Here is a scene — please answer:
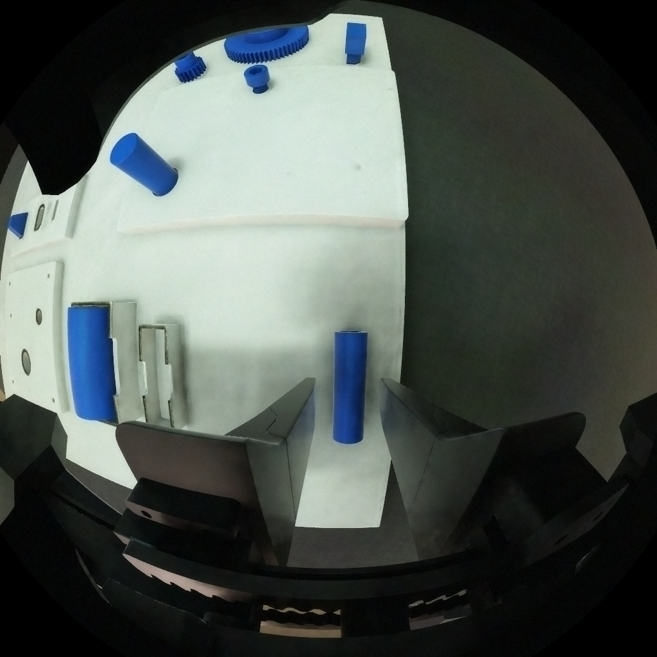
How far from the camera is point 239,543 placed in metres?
0.035

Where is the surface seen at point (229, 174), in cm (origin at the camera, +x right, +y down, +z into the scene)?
(-4.6, -7.2, 10.4)

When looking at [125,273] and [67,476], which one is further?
[67,476]

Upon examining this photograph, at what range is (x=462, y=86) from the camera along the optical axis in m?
0.119

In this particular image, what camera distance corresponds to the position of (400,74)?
0.390 ft

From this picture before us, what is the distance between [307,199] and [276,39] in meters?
0.145

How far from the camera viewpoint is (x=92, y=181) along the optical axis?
0.379 feet

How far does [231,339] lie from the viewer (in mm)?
121

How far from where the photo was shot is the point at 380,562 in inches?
5.32

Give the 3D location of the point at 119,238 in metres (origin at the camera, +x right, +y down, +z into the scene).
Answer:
(-0.125, -0.054, 0.118)

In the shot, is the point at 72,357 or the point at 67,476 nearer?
the point at 72,357

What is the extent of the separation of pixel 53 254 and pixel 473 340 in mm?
293

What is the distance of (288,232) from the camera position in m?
0.119

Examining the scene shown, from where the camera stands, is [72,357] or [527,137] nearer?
[72,357]

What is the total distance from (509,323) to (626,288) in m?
0.166

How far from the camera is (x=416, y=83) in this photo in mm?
119

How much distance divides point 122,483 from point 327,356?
17.5cm
